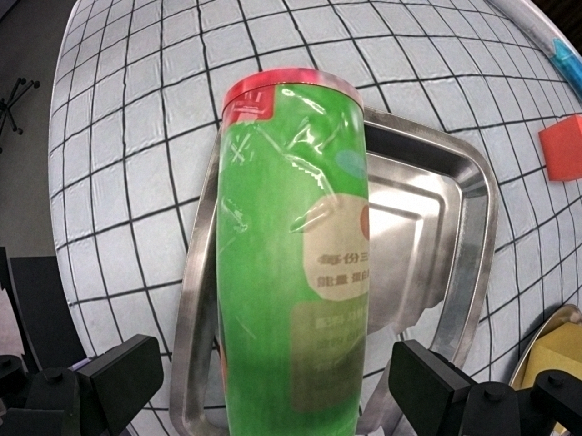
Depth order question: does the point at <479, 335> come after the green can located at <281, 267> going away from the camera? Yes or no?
Yes
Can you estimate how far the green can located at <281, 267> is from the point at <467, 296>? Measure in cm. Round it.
About 13cm
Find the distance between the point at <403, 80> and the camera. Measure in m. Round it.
About 0.15m
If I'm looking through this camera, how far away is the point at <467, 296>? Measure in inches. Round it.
About 5in
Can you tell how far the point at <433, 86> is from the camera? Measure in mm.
About 154mm
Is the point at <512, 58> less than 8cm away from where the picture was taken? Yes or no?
No
